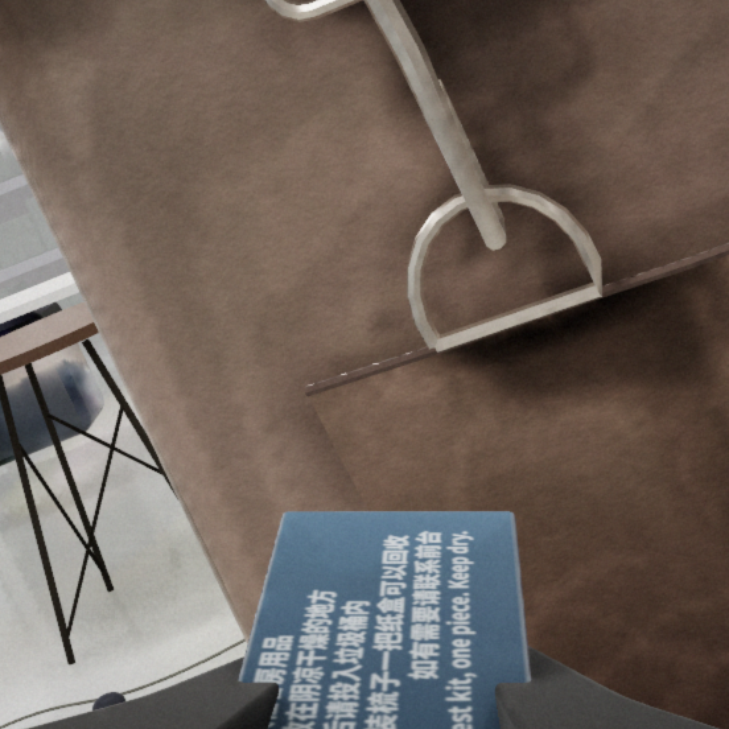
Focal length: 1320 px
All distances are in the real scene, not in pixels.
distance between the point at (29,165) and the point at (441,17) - 8 cm
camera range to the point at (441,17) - 20 cm
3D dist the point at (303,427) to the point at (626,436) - 6 cm
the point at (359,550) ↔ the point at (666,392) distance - 12 cm
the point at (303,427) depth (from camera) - 23 cm
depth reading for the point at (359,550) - 9 cm
